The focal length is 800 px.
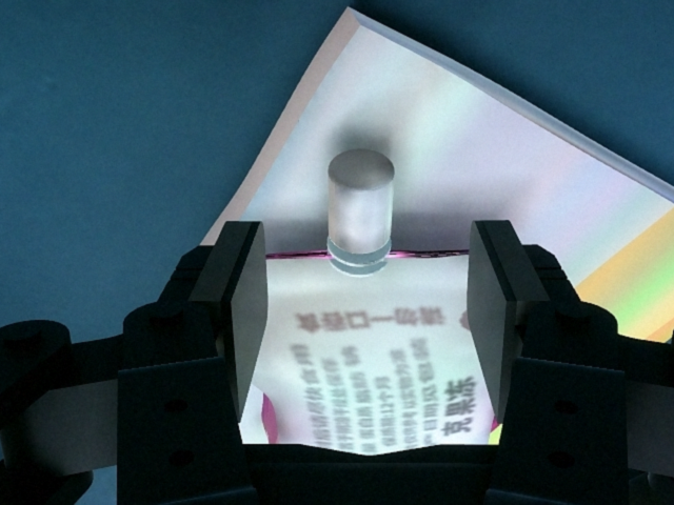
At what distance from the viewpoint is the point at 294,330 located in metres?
0.23

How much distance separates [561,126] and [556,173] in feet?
0.04

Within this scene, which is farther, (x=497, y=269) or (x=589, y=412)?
(x=497, y=269)

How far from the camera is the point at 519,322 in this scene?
0.12 metres

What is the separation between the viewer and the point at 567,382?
0.288 ft

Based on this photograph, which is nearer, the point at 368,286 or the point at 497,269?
the point at 497,269

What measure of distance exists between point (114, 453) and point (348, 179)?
9.8 cm

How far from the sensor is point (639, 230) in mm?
225

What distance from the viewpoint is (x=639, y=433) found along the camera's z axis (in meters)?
0.11

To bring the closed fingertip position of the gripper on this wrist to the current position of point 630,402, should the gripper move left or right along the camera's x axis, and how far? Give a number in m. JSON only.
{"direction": "right", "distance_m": 0.034}

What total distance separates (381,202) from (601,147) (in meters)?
0.06

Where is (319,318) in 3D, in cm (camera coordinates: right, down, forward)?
(-0.5, 1.8, 22.4)

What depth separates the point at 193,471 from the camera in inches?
2.95

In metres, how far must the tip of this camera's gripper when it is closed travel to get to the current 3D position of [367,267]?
0.06

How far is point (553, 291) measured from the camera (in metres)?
0.13

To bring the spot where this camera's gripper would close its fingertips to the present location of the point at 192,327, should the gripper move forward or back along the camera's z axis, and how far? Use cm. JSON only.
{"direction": "back", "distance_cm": 4.2}

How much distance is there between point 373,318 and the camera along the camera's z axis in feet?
0.73

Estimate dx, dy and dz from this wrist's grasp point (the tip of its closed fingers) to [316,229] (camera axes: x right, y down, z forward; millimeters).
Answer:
(-12, -11, 72)

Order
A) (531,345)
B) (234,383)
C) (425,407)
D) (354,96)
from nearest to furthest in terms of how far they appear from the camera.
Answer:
(531,345) < (234,383) < (354,96) < (425,407)

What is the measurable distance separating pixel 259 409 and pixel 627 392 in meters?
0.20

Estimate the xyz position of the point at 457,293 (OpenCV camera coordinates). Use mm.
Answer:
(33, 11, 216)

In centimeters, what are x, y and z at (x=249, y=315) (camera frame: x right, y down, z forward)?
(-1.5, 1.1, 13.8)

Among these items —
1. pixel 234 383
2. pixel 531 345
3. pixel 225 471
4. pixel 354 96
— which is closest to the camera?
pixel 225 471

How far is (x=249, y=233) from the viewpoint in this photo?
14.6 cm

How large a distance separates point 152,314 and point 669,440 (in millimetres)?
73

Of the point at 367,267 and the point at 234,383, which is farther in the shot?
the point at 367,267
